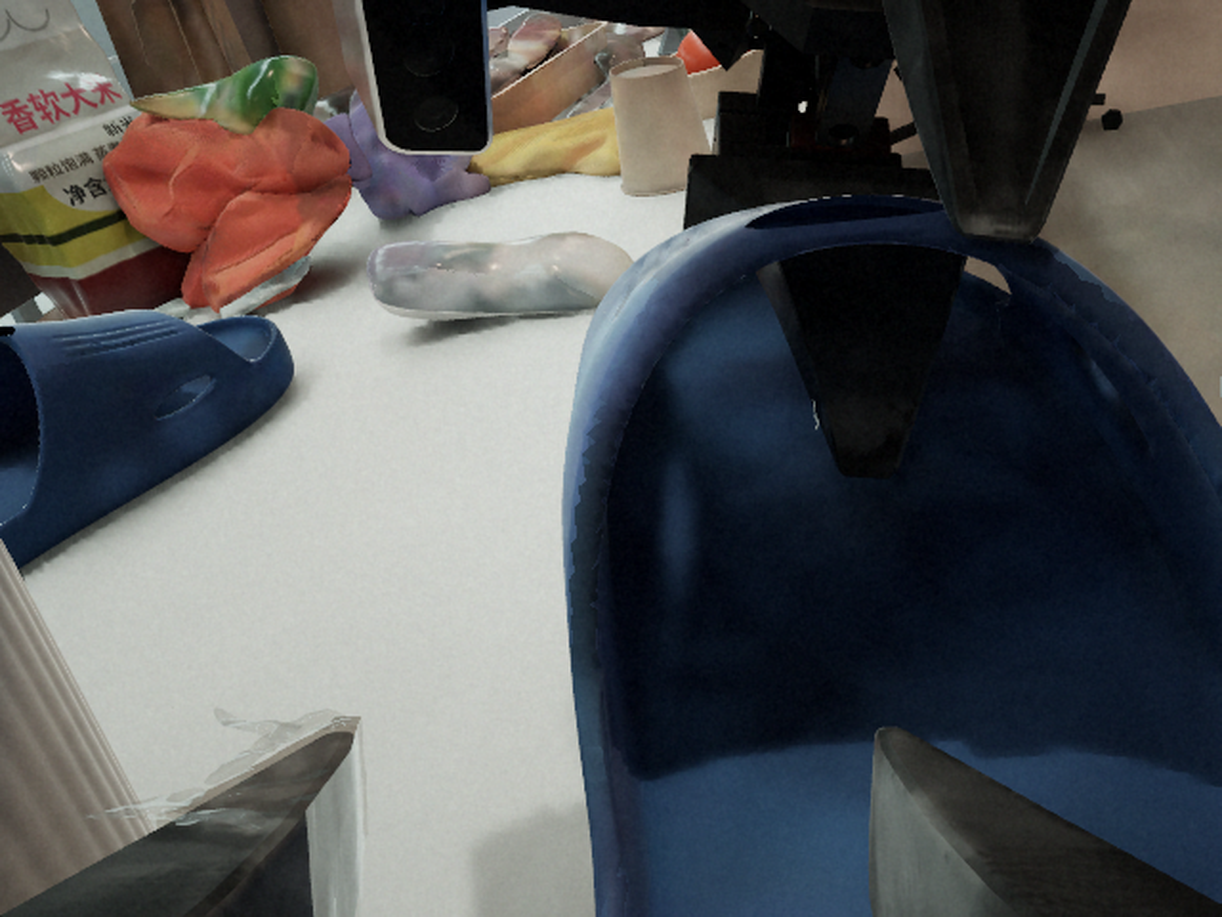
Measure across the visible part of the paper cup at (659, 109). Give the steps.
Actual size ≈ 10.6 cm
Opposite edges: (654, 57), (668, 194)
Size in pixels = √((668 − 654)² + (194 − 57)²) = 138 px
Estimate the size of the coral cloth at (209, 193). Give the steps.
Actual size ≈ 15.6 cm
Opposite edges: (147, 235), (320, 120)
Size in pixels = √((320 − 147)² + (235 − 120)²) = 208 px
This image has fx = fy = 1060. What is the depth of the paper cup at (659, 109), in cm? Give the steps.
Distance = focal length × actual size ÷ size in pixels = 1060 × 10.6 ÷ 138 = 81.4 cm
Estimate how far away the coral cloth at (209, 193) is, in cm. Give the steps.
Distance = focal length × actual size ÷ size in pixels = 1060 × 15.6 ÷ 208 = 79.5 cm
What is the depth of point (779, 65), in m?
0.211
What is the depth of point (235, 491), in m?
0.505
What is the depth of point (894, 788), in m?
0.066
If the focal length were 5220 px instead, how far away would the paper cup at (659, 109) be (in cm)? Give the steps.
Distance = focal length × actual size ÷ size in pixels = 5220 × 10.6 ÷ 138 = 401.0 cm
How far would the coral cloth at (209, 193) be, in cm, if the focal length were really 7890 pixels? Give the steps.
Distance = focal length × actual size ÷ size in pixels = 7890 × 15.6 ÷ 208 = 591.8 cm
